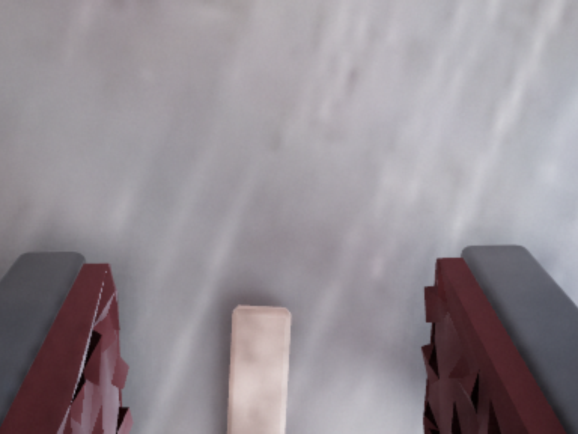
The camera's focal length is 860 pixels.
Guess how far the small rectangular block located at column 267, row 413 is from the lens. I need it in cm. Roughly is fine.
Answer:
That's 8 centimeters.
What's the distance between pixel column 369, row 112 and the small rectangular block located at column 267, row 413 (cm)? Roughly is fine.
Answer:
3 centimeters or so.
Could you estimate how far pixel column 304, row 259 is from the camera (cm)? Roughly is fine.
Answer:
About 8 centimeters.
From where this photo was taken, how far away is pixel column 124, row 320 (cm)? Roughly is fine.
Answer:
Close to 8 centimeters.
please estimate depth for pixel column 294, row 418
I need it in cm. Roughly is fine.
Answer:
Roughly 8 centimeters.
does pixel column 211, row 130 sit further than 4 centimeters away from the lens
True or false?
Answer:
true
